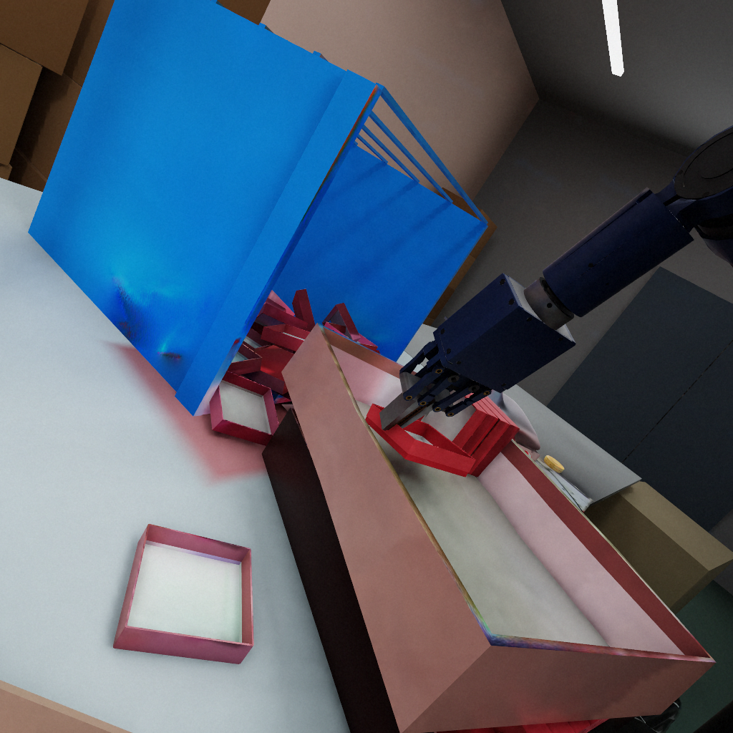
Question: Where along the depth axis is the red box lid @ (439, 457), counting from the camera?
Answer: About 46.8cm from the camera.

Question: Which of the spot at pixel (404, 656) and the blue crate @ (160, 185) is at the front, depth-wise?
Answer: Looks like the spot at pixel (404, 656).

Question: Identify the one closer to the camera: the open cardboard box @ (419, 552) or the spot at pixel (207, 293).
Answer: Looks like the open cardboard box @ (419, 552).

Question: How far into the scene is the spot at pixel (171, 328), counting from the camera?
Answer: Somewhere near 59.8cm.

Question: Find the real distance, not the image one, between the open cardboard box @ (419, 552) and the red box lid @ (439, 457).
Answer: approx 18.3cm

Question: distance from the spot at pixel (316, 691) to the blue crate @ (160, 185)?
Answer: Roughly 59.1cm.

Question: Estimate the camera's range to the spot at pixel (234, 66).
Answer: About 54.9cm from the camera.

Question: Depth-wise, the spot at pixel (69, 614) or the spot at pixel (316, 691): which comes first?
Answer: That would be the spot at pixel (69, 614).

